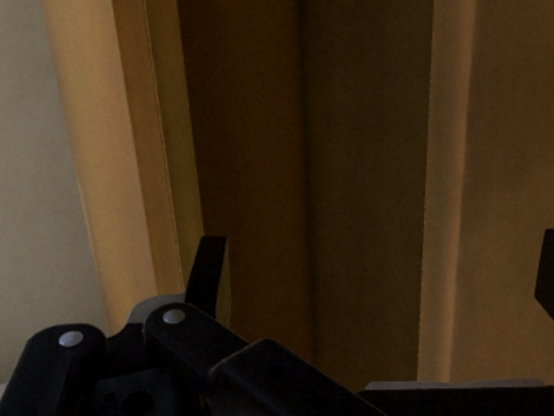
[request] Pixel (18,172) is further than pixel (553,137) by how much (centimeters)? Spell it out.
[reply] Seventy-one centimetres.
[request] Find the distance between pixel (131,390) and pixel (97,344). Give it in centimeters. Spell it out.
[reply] One centimetre.
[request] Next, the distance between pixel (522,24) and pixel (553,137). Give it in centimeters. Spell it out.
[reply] Four centimetres.
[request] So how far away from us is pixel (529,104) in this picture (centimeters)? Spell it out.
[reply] Eighteen centimetres.
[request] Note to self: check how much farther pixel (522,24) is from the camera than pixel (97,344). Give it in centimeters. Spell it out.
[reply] Six centimetres.
